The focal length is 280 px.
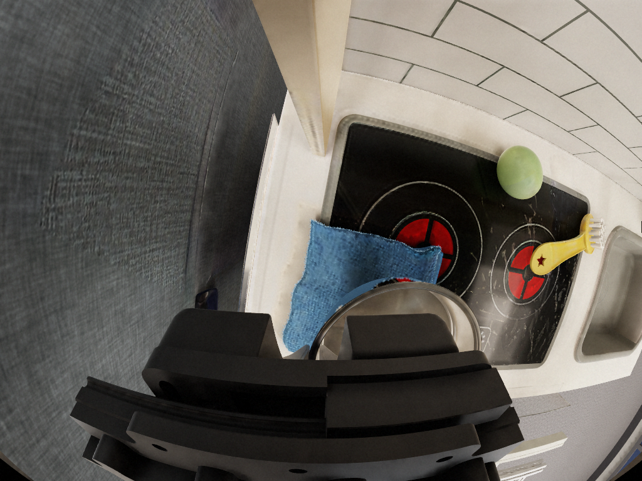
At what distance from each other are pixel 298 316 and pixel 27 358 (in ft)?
0.607

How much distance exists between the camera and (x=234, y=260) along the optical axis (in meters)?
0.447

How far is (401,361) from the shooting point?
3.9 cm

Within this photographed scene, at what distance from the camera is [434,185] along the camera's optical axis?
0.654 ft

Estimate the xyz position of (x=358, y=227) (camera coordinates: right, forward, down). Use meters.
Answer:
(0.028, 0.205, -0.010)

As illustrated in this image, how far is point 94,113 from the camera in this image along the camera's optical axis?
0.340ft

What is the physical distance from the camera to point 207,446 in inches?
1.03

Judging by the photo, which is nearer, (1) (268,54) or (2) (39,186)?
(2) (39,186)

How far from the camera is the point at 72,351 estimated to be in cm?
10.9

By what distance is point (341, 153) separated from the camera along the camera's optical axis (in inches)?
7.76

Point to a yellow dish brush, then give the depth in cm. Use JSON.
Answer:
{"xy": [558, 256], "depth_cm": 19.8}

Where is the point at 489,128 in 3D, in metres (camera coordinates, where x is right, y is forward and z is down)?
(0.144, 0.195, -0.095)

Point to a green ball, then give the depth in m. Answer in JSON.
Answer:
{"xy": [512, 165], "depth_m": 0.165}

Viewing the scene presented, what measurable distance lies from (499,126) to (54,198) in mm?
311

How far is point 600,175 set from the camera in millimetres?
196

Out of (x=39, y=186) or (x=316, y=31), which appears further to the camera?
(x=39, y=186)

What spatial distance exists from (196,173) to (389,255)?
195 millimetres

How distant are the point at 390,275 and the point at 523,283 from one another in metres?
0.137

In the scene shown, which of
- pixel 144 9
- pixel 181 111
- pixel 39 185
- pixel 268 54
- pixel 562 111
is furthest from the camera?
pixel 268 54
